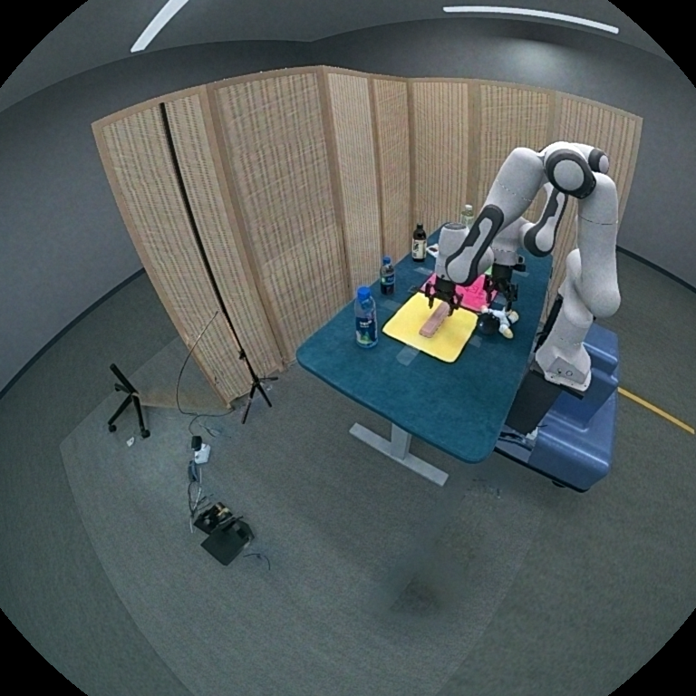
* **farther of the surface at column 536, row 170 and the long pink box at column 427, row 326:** The long pink box at column 427, row 326
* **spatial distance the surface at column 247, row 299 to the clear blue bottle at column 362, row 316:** 83.8cm
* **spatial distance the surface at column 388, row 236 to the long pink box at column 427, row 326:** 138.7cm
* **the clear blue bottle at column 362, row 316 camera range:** 91.0cm
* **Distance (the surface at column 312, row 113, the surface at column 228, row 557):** 208.6cm
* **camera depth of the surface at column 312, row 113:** 105.6cm
